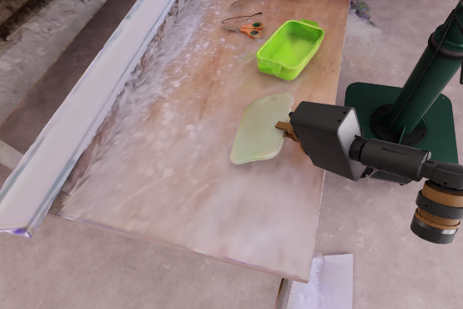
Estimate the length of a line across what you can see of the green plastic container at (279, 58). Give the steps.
Real size ≈ 11.8 cm
Opposite edges: (272, 33), (307, 63)
Apparent size = √((307 − 272)² + (63 − 33)²) = 46 px
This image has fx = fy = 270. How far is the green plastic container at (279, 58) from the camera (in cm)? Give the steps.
Depth = focal length × real size ÷ apparent size = 270 × 11.8 ÷ 46 = 69.3 cm
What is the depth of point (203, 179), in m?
0.550
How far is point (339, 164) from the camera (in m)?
0.449
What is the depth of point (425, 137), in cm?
123.5
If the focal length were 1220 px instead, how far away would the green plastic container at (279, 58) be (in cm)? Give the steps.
Depth = focal length × real size ÷ apparent size = 1220 × 11.8 ÷ 46 = 313.0 cm
